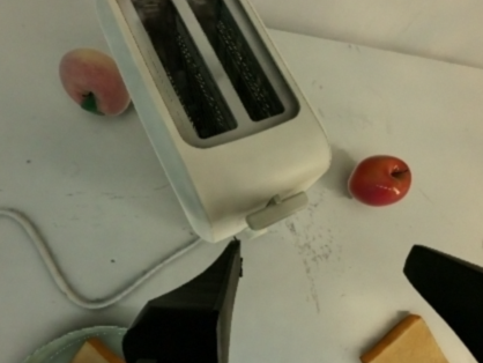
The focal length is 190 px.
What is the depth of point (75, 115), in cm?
28.0
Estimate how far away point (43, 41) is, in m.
0.30
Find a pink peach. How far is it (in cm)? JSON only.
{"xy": [88, 68], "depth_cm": 22.4}
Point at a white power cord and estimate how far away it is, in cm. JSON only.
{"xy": [72, 295], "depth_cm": 22.5}
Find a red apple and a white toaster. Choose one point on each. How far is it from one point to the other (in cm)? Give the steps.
Red apple: pixel (385, 178), depth ~ 26.1 cm
White toaster: pixel (194, 50), depth ~ 16.1 cm
Gap across the image ~ 25.0 cm
Depth gap = 26.1 - 16.1 = 10.0 cm
Straight-line distance = sqrt(gap across the image**2 + depth gap**2) = sqrt(25.0**2 + 10.0**2) = 26.9 cm
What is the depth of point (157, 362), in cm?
4.8
